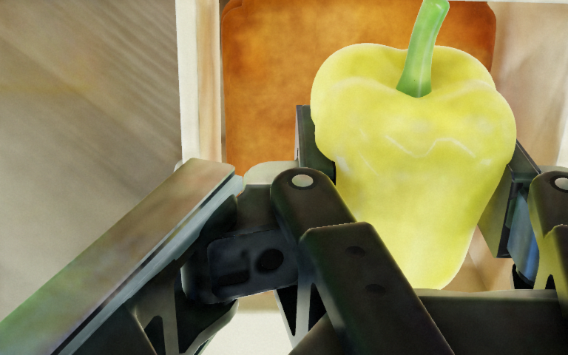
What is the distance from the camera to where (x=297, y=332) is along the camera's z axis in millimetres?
115

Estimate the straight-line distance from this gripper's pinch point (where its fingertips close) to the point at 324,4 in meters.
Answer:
0.061

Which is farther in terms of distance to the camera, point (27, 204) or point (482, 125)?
point (27, 204)

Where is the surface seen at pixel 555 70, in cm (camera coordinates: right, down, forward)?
(7.9, -3.1, 19.0)

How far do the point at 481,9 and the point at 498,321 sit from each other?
0.149 meters

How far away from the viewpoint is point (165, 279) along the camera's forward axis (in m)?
0.102

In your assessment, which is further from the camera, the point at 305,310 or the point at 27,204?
the point at 27,204

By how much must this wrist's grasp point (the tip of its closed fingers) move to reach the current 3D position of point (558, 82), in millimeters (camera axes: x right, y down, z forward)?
(51, -17, 17)

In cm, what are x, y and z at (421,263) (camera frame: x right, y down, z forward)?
(3.2, 2.0, 15.1)

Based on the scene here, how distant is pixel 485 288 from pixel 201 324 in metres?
0.155

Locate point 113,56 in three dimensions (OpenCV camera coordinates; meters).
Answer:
(-0.072, -0.051, 0.273)

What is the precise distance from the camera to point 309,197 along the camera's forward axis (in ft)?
0.394

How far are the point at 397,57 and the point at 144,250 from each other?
0.083m

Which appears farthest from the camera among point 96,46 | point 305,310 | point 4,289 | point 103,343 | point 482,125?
point 4,289

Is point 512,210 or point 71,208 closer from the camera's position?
point 512,210

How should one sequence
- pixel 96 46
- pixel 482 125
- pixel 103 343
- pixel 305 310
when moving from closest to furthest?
pixel 103 343 → pixel 305 310 → pixel 482 125 → pixel 96 46

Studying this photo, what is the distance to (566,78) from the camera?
18.3 centimetres

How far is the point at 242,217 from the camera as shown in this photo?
0.405 ft

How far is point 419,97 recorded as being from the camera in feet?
0.468

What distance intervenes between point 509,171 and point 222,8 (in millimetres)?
148

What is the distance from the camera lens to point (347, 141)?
13.2cm

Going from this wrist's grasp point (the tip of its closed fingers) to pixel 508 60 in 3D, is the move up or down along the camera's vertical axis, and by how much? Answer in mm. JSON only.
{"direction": "up", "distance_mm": 31}

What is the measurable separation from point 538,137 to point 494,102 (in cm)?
7.5

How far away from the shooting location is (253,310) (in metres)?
0.198

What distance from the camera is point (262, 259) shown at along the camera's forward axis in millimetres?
124

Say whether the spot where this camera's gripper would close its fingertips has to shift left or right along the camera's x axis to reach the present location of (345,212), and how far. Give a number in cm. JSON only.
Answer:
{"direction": "left", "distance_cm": 1.7}

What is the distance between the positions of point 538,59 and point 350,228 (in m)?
0.128
